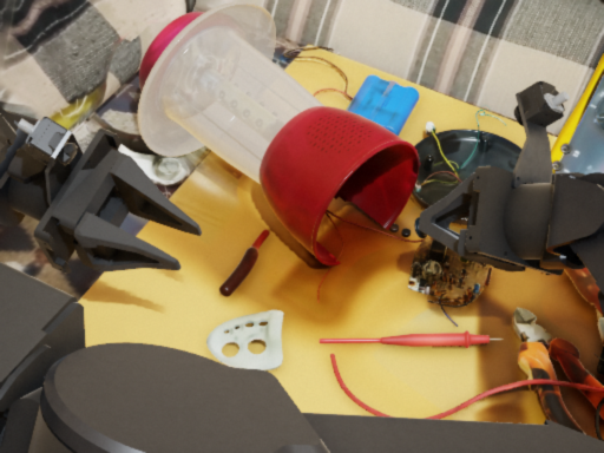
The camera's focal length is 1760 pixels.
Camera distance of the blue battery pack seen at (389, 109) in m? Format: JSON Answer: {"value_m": 1.61}
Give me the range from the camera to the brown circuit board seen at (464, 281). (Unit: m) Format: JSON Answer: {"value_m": 1.48}
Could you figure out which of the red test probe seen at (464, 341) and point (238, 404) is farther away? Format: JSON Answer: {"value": "red test probe seen at (464, 341)"}
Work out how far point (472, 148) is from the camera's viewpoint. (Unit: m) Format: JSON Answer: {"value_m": 1.60}
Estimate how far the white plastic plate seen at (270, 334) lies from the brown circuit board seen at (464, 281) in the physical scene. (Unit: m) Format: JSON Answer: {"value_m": 0.18}
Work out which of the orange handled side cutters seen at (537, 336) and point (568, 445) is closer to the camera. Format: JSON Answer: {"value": "point (568, 445)"}
